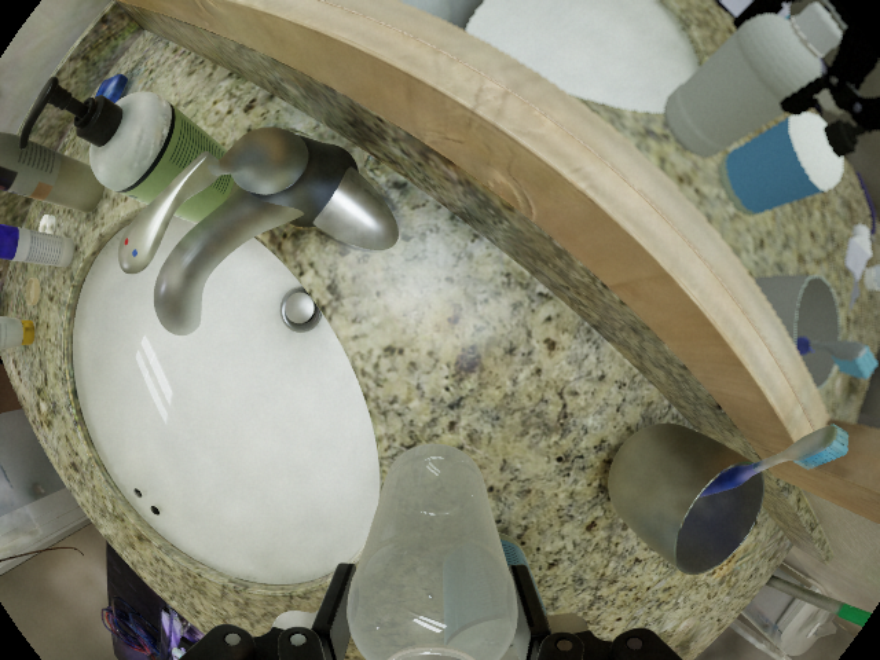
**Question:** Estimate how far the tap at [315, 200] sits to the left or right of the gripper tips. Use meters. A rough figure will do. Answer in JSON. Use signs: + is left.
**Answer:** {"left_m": 0.08}

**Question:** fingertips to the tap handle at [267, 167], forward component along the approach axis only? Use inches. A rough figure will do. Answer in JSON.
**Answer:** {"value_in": 2}

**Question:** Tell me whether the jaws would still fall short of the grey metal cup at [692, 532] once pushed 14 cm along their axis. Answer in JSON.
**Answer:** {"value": false}

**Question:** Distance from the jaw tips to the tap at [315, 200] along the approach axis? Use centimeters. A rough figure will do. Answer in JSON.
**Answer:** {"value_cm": 11}

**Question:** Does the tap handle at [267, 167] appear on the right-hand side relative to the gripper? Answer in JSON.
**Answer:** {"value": false}

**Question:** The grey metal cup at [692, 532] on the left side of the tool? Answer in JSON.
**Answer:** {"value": false}

